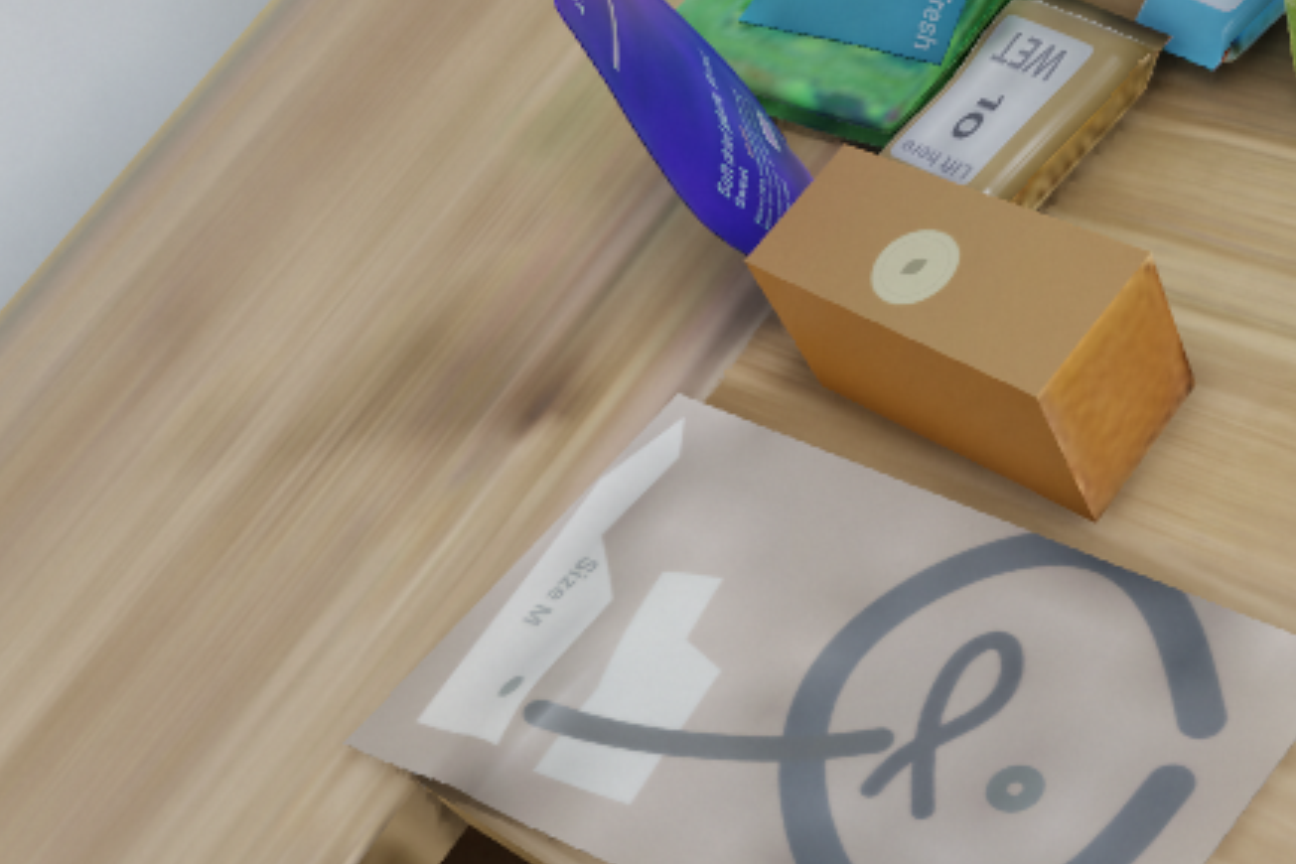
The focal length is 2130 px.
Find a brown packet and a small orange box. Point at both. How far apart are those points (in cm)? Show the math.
Brown packet: at (1071, 64), depth ≈ 84.4 cm
Small orange box: at (931, 305), depth ≈ 73.9 cm
Gap in the image plane ≈ 12.5 cm
Depth gap = 84.4 - 73.9 = 10.5 cm
Total distance = √(gap in the image plane² + depth gap²) = √(12.5² + 10.5²) = 16.3 cm
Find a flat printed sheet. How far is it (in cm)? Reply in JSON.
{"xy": [785, 612], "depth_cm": 79.0}
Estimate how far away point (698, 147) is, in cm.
81.3
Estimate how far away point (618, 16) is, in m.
0.788
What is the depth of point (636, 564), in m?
0.830
